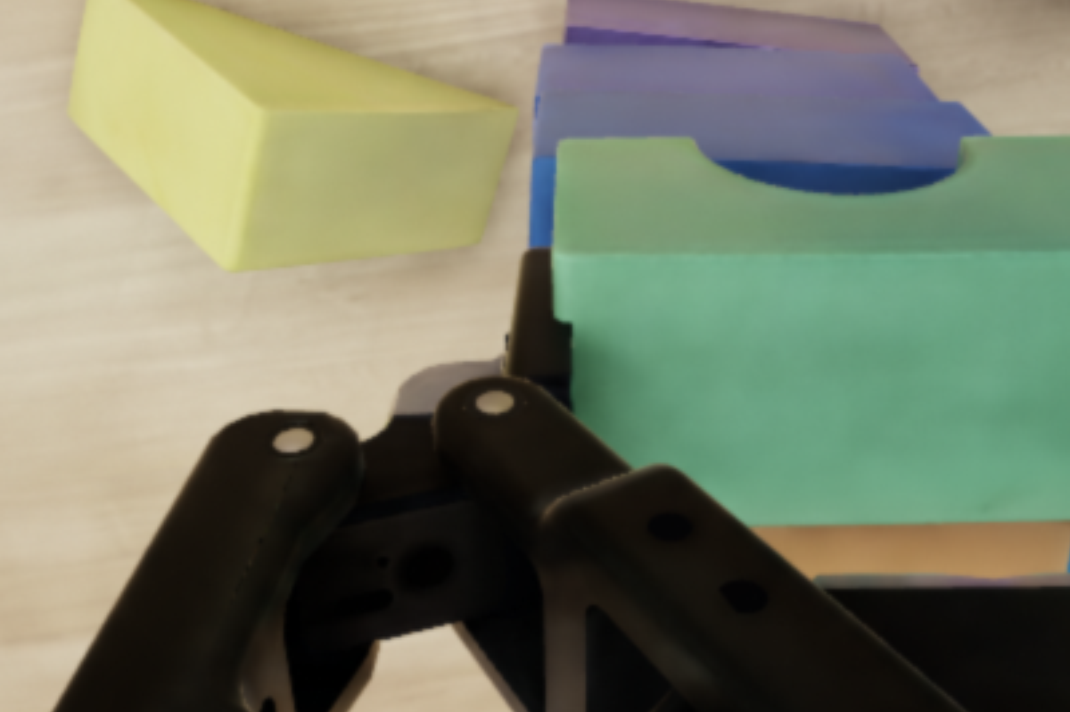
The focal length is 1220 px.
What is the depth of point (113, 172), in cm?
30.1
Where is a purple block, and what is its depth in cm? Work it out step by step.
Location: (718, 22)
Opposite edges: (564, 15), (895, 40)
Size in the image = √((895 − 564)² + (40 − 15)²) = 332 px
Real size ≈ 7.6 cm
Depth = focal length × real size ÷ size in the image = 1220 × 7.6 ÷ 332 = 27.9 cm
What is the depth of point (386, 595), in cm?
11.6
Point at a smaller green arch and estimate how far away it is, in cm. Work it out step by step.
Location: (929, 386)
Opposite edges: (886, 193), (888, 524)
Size in the image = √((888 − 886)² + (524 − 193)²) = 331 px
Real size ≈ 4.1 cm
Depth = focal length × real size ÷ size in the image = 1220 × 4.1 ÷ 331 = 15.1 cm
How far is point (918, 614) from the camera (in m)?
0.10
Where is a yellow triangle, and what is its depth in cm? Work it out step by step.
Location: (314, 175)
Opposite edges: (69, 88), (486, 226)
Size in the image = √((486 − 69)² + (226 − 88)²) = 439 px
Real size ≈ 10.2 cm
Depth = focal length × real size ÷ size in the image = 1220 × 10.2 ÷ 439 = 28.3 cm
